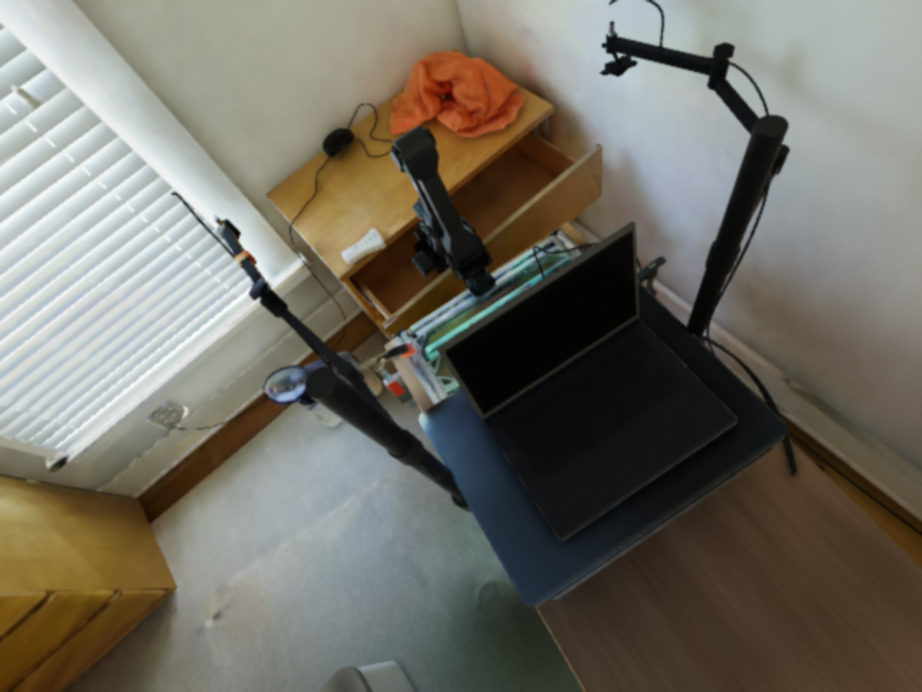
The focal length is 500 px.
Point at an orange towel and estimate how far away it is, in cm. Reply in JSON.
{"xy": [470, 101], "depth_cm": 146.1}
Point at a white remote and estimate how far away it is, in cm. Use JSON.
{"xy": [347, 254], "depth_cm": 138.0}
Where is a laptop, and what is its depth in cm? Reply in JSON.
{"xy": [600, 420], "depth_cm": 86.3}
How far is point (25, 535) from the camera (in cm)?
153.1
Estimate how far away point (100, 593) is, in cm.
159.7
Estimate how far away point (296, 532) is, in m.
1.888
